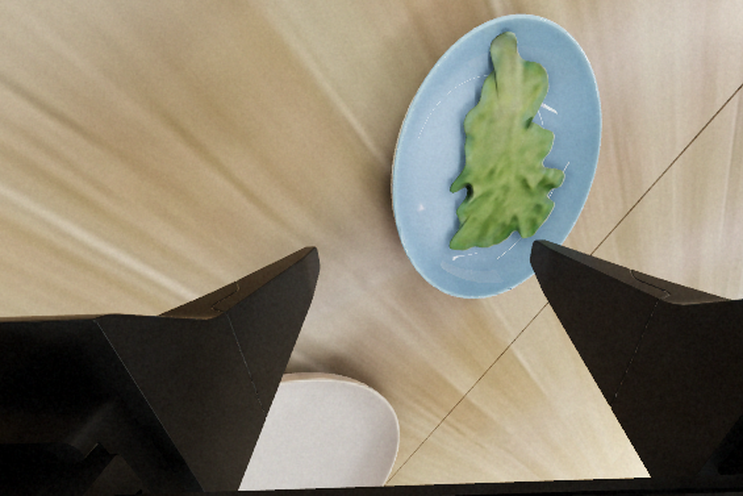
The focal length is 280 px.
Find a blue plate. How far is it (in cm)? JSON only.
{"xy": [435, 224], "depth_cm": 21.9}
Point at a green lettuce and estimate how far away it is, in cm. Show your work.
Position in the image: (508, 174)
Edges: (495, 244), (531, 62)
Apparent span = √((531 - 495)² + (244 - 62)²) = 186 px
Actual span ≈ 14.1 cm
Distance from the camera = focal length × actual span / apparent span = 280 × 14.1 / 186 = 21.2 cm
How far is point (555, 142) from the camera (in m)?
0.247
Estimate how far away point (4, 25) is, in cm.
10.3
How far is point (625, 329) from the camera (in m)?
0.071
